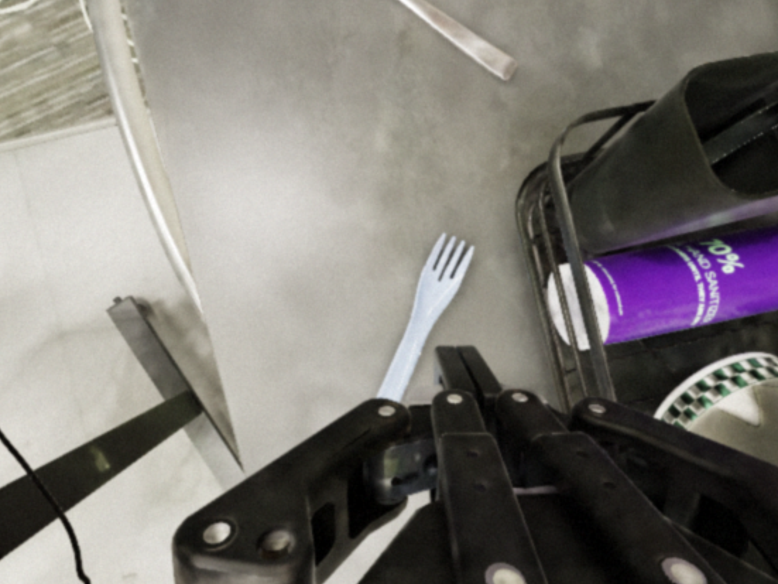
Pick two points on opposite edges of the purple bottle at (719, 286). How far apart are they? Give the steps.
Real size ≈ 4.6 cm
Edge pixels: (710, 236), (726, 320)
Apparent size = √((726 − 710)² + (320 − 236)²) = 86 px
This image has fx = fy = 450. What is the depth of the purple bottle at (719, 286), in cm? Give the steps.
Depth = focal length × real size / apparent size = 450 × 4.6 / 86 = 24.1 cm
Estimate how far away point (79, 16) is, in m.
1.169
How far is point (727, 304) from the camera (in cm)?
23.3
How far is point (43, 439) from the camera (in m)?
1.103
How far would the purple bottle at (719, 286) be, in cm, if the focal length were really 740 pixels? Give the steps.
Depth = focal length × real size / apparent size = 740 × 4.6 / 86 = 39.6 cm
